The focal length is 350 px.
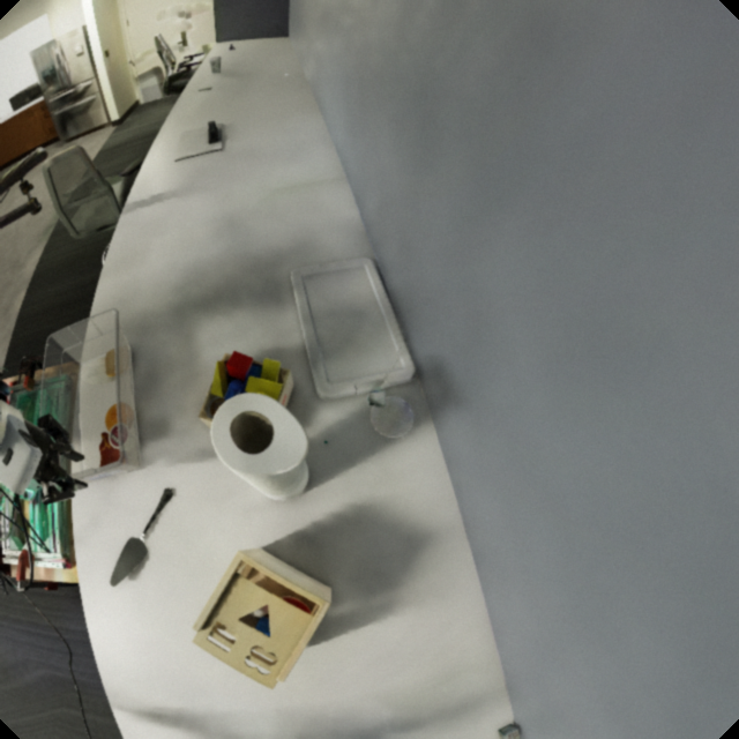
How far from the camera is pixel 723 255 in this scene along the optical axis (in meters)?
0.119

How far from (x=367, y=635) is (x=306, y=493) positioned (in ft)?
0.899

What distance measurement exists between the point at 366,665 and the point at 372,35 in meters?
1.228

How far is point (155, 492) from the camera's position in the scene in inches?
21.06

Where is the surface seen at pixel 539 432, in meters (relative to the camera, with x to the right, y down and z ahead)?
(0.181, 0.067, 0.338)

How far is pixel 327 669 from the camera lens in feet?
1.417

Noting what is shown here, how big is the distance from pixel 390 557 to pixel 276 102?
1.852 meters

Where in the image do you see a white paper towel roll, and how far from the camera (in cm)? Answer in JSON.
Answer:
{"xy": [271, 453], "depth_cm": 33.0}

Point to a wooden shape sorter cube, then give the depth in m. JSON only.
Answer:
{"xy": [248, 592], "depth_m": 0.379}

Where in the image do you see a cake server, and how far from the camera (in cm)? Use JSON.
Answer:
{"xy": [133, 544], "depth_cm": 47.9}

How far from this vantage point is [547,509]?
332mm

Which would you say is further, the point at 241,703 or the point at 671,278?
the point at 241,703

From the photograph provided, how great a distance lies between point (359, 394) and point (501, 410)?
0.318 m

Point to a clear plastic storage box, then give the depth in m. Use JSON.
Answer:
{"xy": [59, 387], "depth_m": 0.530}

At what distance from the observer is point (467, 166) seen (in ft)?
1.213

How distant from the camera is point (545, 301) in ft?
0.980

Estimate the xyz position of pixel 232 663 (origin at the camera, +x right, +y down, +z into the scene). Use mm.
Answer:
(-183, 392, 326)

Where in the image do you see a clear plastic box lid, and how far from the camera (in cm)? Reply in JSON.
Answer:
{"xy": [331, 312], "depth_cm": 73.9}

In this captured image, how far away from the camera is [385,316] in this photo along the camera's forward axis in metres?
0.744

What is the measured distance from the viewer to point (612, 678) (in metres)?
0.198

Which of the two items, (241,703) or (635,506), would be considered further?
(241,703)
